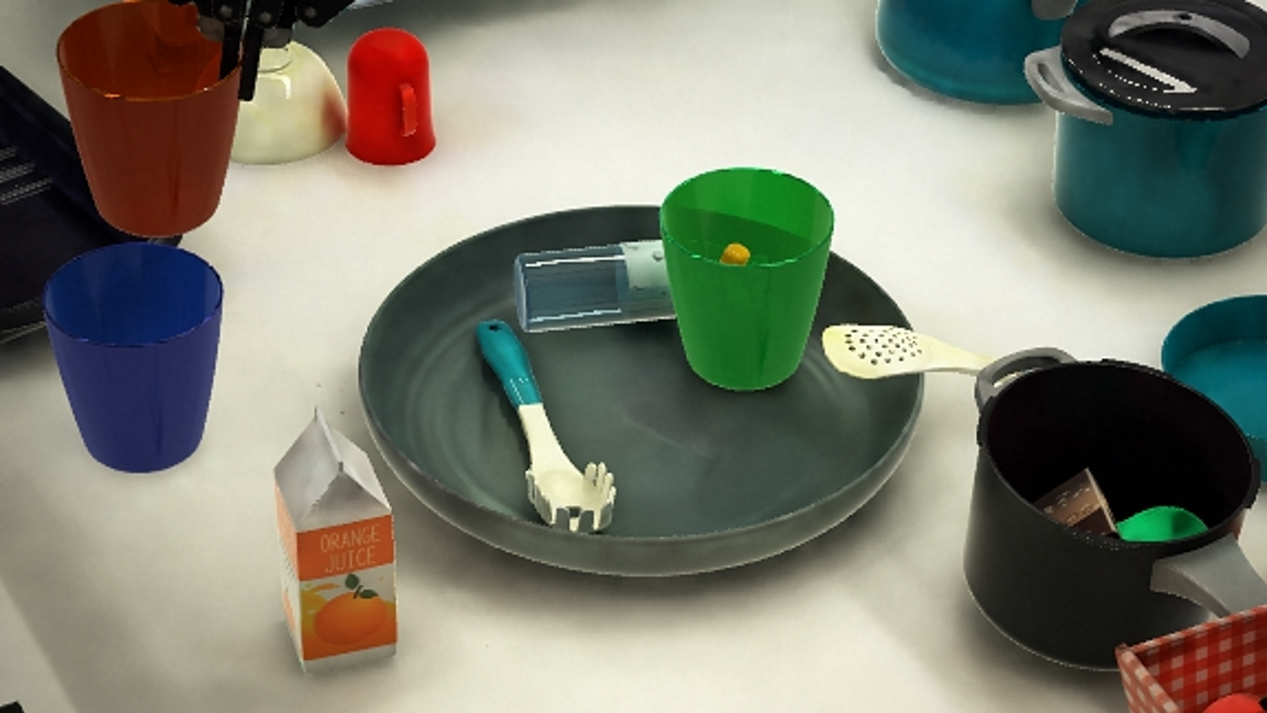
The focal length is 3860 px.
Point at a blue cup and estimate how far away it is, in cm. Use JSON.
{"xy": [115, 346], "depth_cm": 163.5}
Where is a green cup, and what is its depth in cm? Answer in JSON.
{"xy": [777, 223], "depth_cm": 175.3}
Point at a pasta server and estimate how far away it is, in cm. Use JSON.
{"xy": [546, 480], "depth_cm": 167.8}
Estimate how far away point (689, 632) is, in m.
1.617
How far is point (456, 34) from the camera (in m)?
1.997
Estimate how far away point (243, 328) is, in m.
1.783
